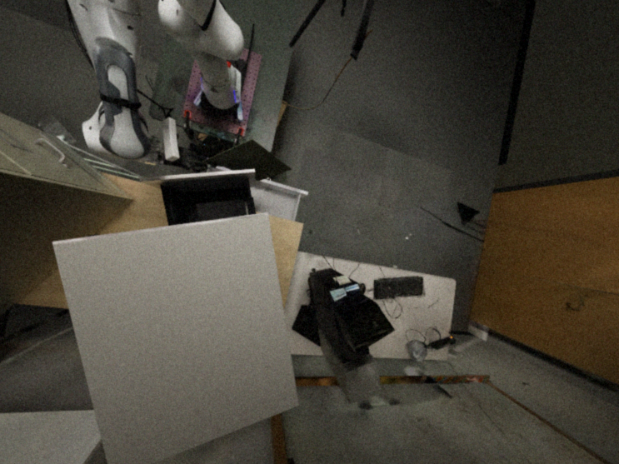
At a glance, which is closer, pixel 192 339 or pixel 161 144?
pixel 192 339

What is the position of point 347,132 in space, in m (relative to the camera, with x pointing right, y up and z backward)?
(0.423, 1.103, -2.172)

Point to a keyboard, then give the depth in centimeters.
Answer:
(380, 291), 152.6 centimeters

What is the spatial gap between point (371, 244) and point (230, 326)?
2.08m

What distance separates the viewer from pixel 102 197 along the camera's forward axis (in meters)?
0.76

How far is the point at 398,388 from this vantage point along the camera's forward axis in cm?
130.2

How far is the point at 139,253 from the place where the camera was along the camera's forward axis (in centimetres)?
37.5

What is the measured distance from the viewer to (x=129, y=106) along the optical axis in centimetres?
43.9

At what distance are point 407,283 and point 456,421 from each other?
2.688ft

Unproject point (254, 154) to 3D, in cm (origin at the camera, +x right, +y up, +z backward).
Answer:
(-21.9, 30.7, -76.9)

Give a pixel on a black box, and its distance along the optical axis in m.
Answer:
[367, 328], 0.888 m

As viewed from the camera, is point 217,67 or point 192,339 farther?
point 217,67

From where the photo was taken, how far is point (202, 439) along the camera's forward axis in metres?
0.42

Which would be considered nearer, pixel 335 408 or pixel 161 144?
pixel 161 144

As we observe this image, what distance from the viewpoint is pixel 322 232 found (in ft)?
6.99

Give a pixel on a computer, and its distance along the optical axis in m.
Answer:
[326, 281], 1.131 m

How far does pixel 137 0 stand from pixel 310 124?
1.84 metres

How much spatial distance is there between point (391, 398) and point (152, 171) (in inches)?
98.10

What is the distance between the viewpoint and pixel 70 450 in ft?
1.46

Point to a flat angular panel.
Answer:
[242, 152]

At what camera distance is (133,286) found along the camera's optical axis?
374 mm
